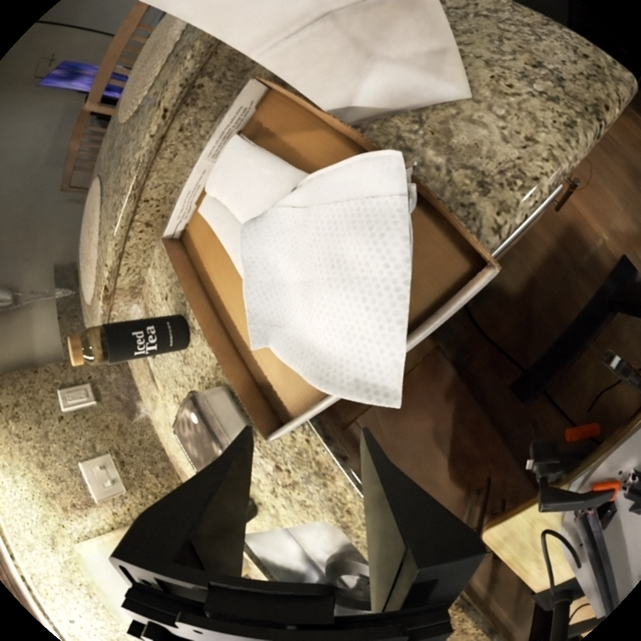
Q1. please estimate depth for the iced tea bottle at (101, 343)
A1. 13.9 inches

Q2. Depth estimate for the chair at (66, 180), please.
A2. 35.3 inches

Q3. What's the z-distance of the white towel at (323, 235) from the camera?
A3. 8.6 inches

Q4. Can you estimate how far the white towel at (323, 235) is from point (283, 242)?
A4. 2.5 inches

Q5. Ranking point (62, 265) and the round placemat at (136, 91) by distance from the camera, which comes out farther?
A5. point (62, 265)

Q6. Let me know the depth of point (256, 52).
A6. 5.7 inches

